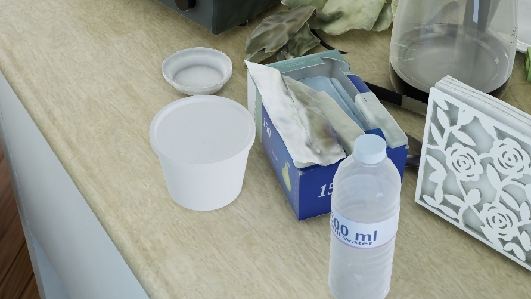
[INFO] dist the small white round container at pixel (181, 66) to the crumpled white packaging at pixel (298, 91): 25.0 cm
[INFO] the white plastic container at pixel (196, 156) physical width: 10.8 cm
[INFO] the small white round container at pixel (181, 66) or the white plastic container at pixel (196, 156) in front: the white plastic container
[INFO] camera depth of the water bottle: 87.5 cm
